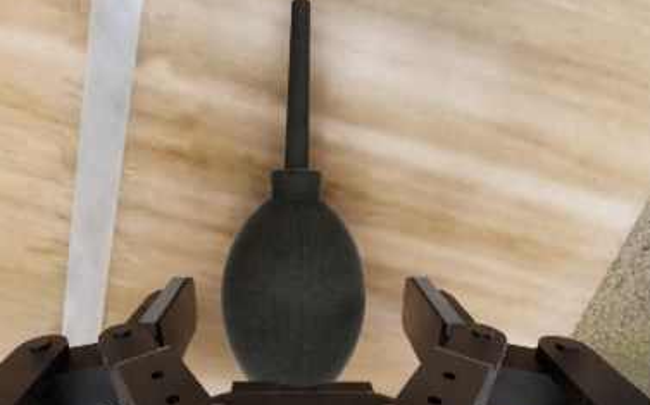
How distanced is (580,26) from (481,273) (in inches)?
3.87

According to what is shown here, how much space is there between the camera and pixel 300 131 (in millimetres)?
134

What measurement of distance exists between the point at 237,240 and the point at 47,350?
0.207 feet

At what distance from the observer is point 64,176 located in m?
0.155

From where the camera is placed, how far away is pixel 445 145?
16.5cm

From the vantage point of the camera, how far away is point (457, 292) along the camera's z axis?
179 mm

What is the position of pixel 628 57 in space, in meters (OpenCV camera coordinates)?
(0.110, -0.051, 0.163)

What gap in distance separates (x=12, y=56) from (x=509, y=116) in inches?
7.53

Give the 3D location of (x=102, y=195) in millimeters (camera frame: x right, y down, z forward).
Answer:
(-94, -2, 158)

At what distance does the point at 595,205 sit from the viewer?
0.174 metres

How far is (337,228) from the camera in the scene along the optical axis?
13.1 centimetres

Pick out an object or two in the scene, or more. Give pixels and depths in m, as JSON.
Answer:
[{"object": "black air blower", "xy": [295, 288], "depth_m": 0.117}]

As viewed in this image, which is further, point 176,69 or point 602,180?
point 602,180

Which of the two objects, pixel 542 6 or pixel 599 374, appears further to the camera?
pixel 542 6

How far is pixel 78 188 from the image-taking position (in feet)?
0.514

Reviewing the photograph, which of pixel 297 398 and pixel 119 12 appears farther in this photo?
pixel 119 12

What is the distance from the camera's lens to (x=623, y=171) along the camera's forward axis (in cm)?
17.2

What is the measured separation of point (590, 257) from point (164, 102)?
0.621ft
